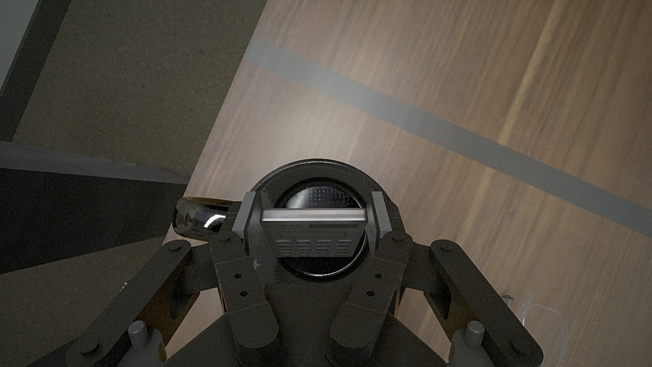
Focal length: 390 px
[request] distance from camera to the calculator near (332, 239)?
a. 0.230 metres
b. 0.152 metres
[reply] a.
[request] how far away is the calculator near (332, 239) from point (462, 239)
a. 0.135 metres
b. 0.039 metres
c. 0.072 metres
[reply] a.
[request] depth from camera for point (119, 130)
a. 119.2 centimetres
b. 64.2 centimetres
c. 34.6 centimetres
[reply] a.
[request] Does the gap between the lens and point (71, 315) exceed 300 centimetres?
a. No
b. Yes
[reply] a.
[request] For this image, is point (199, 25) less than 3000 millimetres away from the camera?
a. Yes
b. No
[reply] a.
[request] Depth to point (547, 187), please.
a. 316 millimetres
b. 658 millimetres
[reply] a.
